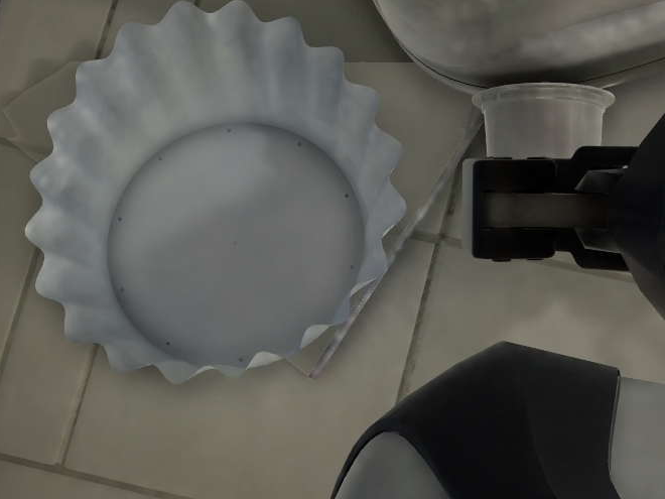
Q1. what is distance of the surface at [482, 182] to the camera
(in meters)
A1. 0.593

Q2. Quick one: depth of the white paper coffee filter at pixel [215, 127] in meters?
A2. 0.795

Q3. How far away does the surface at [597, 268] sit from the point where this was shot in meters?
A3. 0.627

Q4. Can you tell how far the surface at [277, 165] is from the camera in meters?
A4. 0.788

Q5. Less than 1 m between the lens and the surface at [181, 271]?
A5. Yes.

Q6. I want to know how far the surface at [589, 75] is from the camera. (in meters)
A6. 0.763

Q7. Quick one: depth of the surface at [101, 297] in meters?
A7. 0.768

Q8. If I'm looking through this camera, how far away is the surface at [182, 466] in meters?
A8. 0.758

